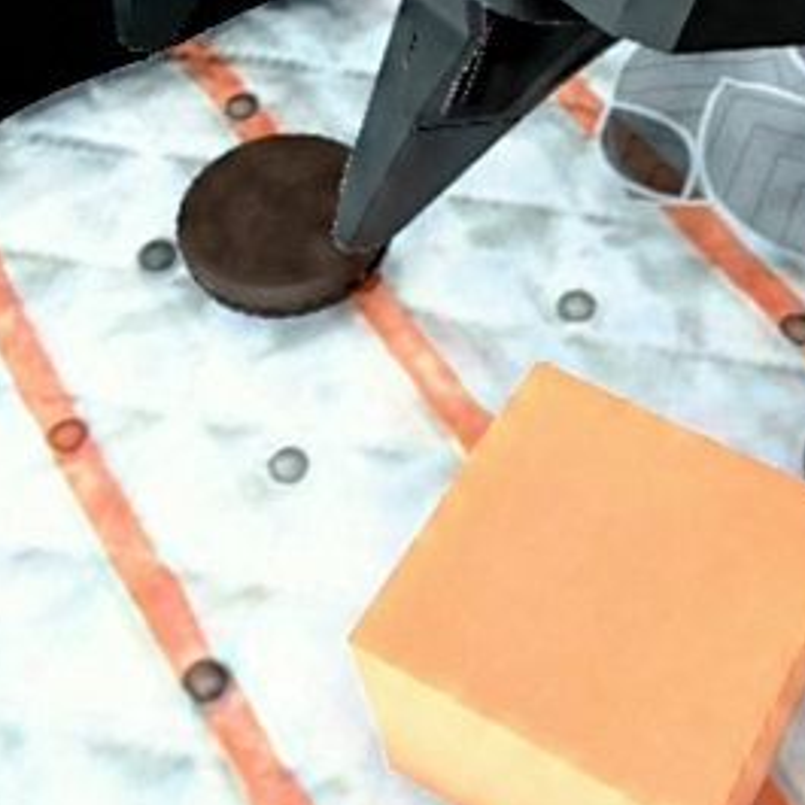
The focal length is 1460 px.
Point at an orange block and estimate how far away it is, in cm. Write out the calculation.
Position in the image: (584, 581)
Edge pixels: (407, 548), (786, 729)
Size in the image = sqrt((786 - 407)**2 + (729 - 548)**2) = 420 px
Real size ~ 6.4 cm
Distance = focal length * real size / size in the image = 1460 * 6.4 / 420 = 22.2 cm
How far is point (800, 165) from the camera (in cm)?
34.0
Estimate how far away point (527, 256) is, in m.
0.327
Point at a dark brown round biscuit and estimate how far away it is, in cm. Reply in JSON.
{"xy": [274, 208], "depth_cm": 32.1}
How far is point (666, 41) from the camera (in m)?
0.180
